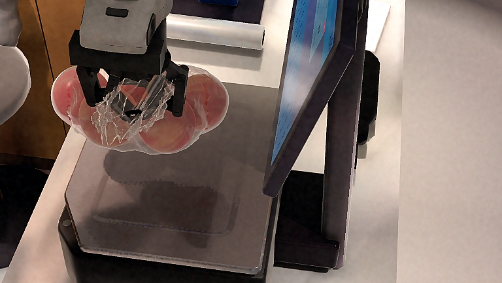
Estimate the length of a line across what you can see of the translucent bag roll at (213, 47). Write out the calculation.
Real size: about 9.3 cm
Endpoints: (211, 64), (217, 19)
Size in the image = sqrt((217 - 211)^2 + (64 - 19)^2) = 45 px
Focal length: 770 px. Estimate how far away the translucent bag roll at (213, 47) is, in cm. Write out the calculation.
Distance = focal length * real size / size in the image = 770 * 9.3 / 45 = 159.1 cm
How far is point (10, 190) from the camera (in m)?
2.28
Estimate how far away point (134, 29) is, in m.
0.73
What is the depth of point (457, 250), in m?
2.21
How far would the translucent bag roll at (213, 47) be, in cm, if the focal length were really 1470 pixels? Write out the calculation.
Distance = focal length * real size / size in the image = 1470 * 9.3 / 45 = 303.8 cm
